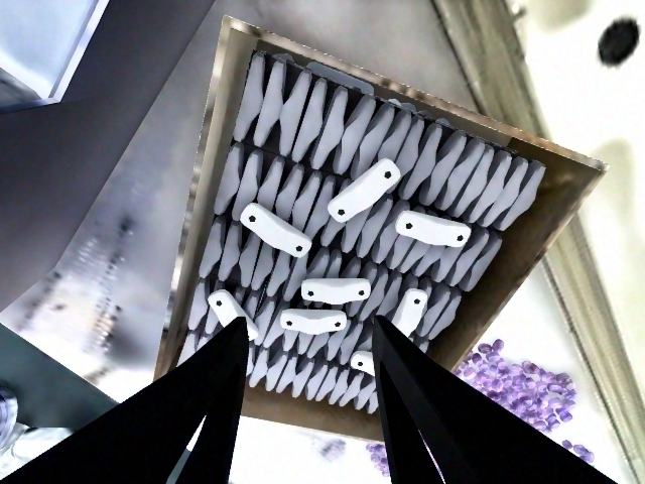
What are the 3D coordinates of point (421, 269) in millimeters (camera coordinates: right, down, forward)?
(42, 12, 147)

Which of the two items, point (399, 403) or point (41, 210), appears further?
point (41, 210)

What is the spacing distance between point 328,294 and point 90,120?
0.102 meters

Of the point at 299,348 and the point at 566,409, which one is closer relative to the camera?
the point at 299,348

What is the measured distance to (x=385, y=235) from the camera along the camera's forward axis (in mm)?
138

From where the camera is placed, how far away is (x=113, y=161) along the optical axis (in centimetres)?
15.8

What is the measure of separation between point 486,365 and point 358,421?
4.13 inches

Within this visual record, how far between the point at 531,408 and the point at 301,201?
0.249 metres

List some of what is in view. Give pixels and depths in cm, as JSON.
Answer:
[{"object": "white bracket", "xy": [318, 293], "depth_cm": 14.3}]

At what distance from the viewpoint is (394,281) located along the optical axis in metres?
0.149

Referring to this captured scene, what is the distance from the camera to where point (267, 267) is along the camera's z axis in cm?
14.4

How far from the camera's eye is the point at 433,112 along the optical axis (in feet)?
0.520

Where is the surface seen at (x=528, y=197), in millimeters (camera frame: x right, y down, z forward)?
(78, -17, 132)

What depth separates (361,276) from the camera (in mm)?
151

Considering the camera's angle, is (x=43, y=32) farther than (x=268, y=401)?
No

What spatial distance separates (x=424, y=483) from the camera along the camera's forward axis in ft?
0.286

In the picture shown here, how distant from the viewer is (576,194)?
0.398 ft

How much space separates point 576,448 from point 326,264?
11.82 inches
